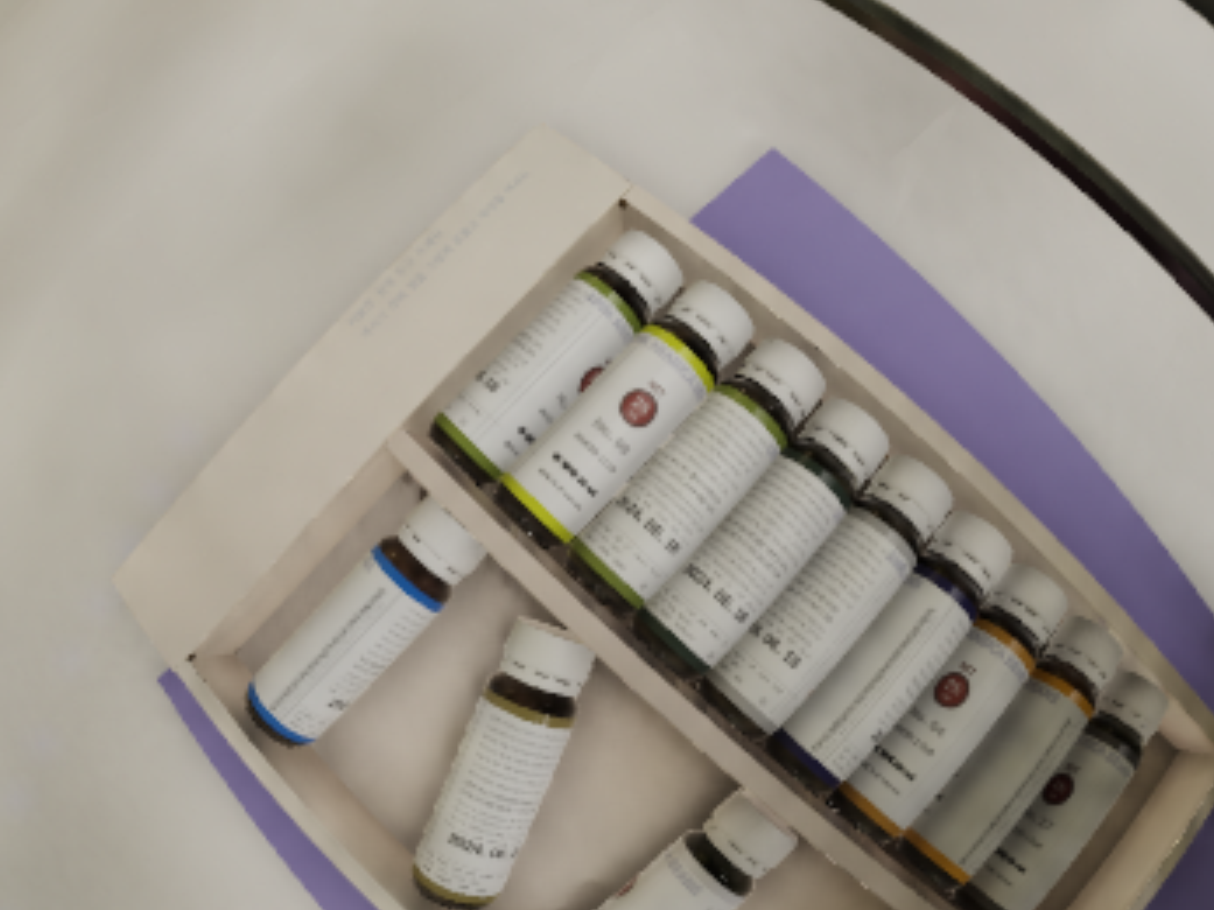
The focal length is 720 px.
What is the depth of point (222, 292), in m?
0.236
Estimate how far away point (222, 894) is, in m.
0.174
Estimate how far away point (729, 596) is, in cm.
15.3
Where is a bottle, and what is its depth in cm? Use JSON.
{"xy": [530, 369], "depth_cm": 17.8}
